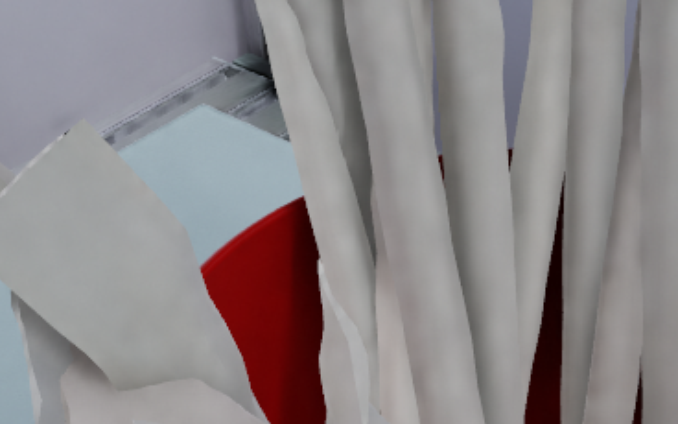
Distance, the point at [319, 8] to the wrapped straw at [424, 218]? Approximately 35 millimeters
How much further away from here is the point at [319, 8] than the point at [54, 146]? Approximately 110 millimeters
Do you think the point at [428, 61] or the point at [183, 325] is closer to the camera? The point at [183, 325]
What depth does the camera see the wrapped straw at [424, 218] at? Approximately 207 millimeters
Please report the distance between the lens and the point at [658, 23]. Approximately 207 millimeters
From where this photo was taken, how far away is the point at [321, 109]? Approximately 210 millimeters
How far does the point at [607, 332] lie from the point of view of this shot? Approximately 217 millimeters
